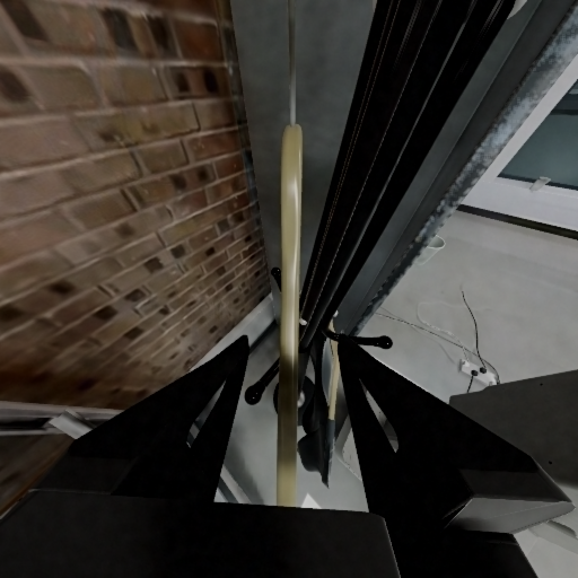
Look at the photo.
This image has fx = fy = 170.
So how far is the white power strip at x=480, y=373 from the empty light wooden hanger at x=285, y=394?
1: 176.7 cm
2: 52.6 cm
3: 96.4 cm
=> 1
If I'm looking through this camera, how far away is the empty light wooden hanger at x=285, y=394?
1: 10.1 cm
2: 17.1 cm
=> 1
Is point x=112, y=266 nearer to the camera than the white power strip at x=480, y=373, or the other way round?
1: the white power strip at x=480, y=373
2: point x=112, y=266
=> 2
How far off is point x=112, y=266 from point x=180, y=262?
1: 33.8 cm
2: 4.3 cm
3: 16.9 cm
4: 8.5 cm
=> 3
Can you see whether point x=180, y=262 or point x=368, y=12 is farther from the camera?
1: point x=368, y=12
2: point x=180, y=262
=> 2
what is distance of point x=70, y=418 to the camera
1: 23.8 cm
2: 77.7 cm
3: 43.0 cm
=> 3
